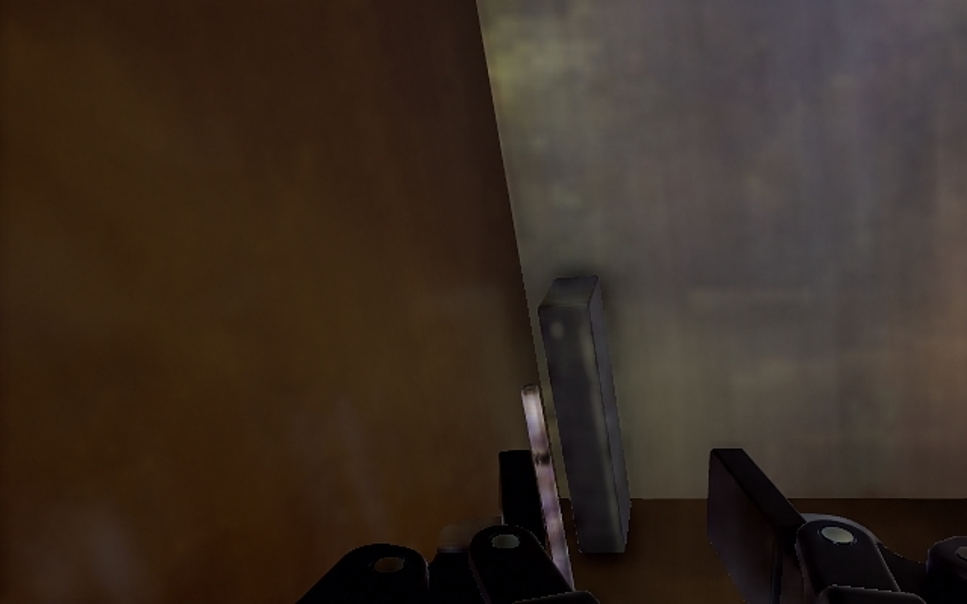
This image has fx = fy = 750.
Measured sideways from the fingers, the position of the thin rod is 0.5 inches to the left.
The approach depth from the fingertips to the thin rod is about 2.2 inches.
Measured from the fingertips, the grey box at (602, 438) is 6.4 inches away.
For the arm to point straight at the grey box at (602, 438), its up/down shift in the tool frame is 1.9 inches down.
